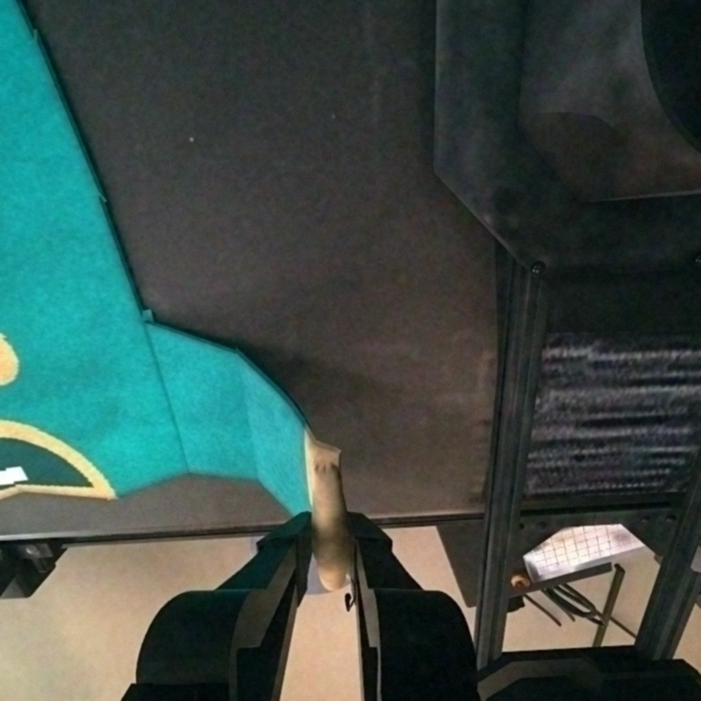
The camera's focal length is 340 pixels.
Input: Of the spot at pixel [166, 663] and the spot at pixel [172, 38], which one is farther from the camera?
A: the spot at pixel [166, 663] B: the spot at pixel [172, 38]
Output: B: the spot at pixel [172, 38]
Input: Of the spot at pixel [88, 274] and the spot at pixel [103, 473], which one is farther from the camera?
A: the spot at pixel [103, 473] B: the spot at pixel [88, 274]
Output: A: the spot at pixel [103, 473]
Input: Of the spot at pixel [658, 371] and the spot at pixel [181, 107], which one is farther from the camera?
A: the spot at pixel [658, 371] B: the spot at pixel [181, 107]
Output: A: the spot at pixel [658, 371]
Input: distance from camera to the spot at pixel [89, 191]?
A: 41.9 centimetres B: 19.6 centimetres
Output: B: 19.6 centimetres
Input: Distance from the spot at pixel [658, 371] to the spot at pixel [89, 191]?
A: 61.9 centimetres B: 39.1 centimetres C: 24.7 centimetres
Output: B: 39.1 centimetres
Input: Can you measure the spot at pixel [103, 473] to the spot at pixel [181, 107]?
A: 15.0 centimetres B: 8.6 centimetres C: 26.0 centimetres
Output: C: 26.0 centimetres
